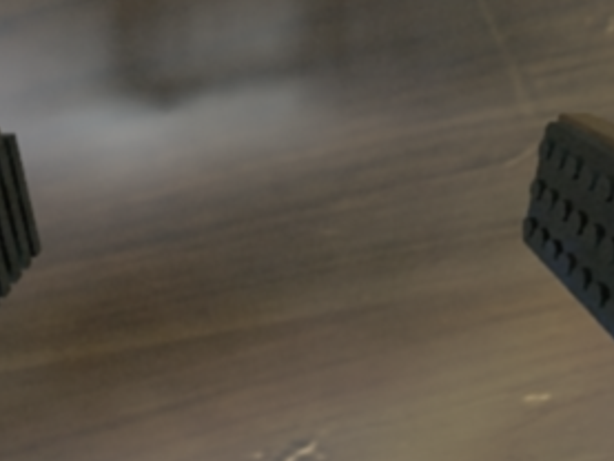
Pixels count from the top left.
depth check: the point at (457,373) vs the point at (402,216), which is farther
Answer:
the point at (457,373)
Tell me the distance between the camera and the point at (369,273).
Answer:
16.6 centimeters
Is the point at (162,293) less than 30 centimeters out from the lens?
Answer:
yes
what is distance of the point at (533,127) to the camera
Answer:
15.7 centimeters
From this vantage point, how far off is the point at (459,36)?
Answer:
14.5 centimeters
